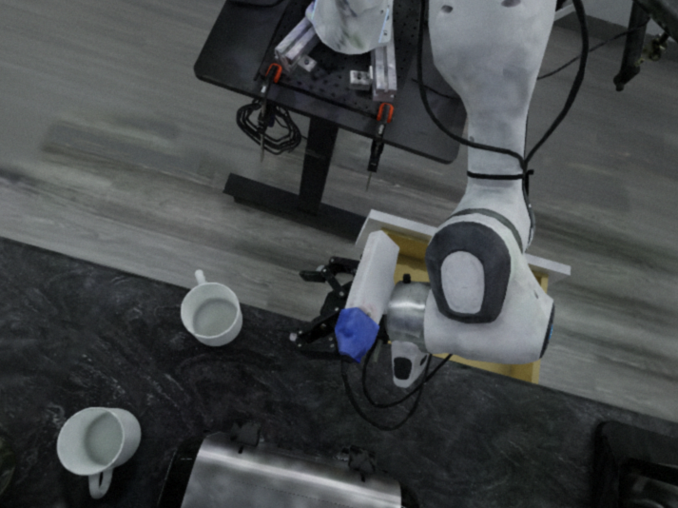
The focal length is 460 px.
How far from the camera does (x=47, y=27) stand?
6.107ft

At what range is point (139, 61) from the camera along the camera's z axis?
186.8 cm

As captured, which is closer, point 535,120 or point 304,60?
point 304,60

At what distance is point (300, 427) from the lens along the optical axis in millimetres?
678

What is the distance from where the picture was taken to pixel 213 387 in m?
0.68

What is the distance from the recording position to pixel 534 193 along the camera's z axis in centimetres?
191.8

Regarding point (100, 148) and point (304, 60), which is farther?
point (100, 148)

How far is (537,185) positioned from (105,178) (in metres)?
1.70

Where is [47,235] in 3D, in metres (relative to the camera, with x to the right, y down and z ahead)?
(-1.012, -0.064, 1.586)

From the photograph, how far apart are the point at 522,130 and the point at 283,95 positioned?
627 mm

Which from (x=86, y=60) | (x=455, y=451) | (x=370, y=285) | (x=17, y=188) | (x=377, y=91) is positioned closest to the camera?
(x=370, y=285)

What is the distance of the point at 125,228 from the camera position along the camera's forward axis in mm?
1632

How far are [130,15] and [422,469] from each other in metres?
2.07

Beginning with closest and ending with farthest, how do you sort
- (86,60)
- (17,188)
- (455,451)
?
(455,451) → (17,188) → (86,60)

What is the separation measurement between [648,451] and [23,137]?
6.723 ft

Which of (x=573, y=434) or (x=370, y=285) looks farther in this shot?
(x=573, y=434)

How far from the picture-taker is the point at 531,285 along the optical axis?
0.48 meters

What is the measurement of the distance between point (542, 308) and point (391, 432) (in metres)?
0.33

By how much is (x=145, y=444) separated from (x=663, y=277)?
2.00 metres

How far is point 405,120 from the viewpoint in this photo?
103.2 centimetres

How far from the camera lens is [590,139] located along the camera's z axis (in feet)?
6.73

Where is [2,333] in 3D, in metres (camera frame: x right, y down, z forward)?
(-0.491, 0.116, 0.664)

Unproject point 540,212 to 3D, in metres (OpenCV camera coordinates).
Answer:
(0.820, -0.168, 1.891)
